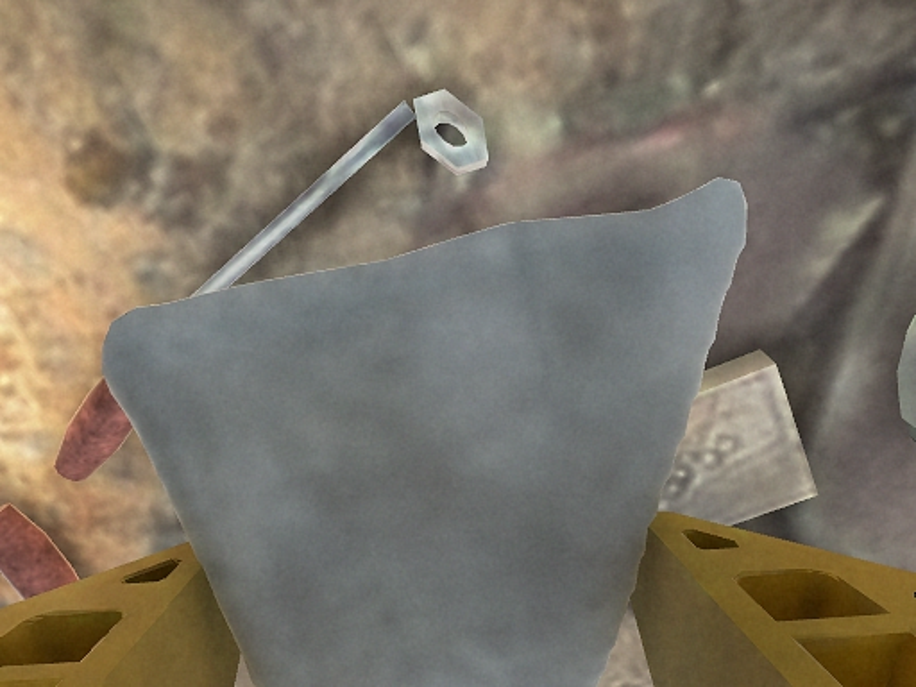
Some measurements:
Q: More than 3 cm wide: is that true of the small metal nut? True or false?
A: False
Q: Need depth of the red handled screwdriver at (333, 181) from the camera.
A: ~18.9 cm
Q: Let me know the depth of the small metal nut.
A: ~17.7 cm
